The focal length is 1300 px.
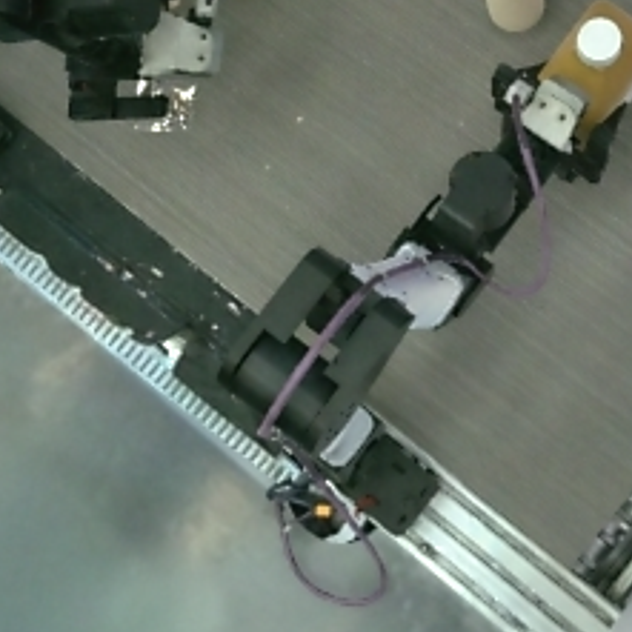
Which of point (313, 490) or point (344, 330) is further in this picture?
point (313, 490)

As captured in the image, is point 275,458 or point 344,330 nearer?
point 344,330

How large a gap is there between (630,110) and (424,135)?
21.7 cm

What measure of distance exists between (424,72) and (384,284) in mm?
460

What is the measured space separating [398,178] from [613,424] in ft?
1.110

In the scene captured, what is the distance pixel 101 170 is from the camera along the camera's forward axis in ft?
4.721

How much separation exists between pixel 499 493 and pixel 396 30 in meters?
0.502

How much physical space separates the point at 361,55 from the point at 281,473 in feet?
1.483

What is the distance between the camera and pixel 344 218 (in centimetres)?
137.5

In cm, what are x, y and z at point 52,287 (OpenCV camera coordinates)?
(-28.5, -3.2, 143.7)

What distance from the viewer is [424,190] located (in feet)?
4.460

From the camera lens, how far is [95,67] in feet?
3.984

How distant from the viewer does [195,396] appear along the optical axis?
4.559 feet

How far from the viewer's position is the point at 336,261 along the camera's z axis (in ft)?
3.150

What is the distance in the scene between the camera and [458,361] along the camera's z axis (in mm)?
1333

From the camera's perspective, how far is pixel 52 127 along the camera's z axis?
145.7 centimetres

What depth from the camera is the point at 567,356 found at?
131.0 cm

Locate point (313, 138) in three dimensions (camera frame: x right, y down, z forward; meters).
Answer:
(-0.003, -0.190, 1.392)

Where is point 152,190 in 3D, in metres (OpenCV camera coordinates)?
(-0.177, -0.137, 1.424)

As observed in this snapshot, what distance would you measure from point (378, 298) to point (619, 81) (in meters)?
0.345
